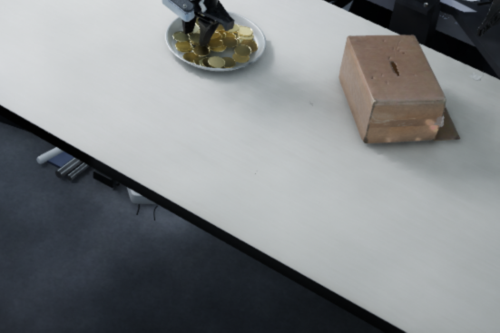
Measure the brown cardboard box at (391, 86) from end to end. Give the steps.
Actual size ≈ 21.7 cm
Opposite edges: (372, 35), (412, 141)
Size in pixels = sqrt((412 - 372)^2 + (141 - 35)^2) = 113 px
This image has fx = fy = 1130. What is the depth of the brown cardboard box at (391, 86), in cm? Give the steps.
Distance from the camera = focal length * actual size / size in pixels = 1130 * 21.7 / 113 = 217.0 cm
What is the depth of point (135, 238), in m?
2.868
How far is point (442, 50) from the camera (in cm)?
252.7
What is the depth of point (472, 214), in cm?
192.9
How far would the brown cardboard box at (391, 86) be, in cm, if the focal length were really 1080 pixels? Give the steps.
Distance from the camera = focal length * actual size / size in pixels = 1080 * 21.7 / 113 = 207.4 cm
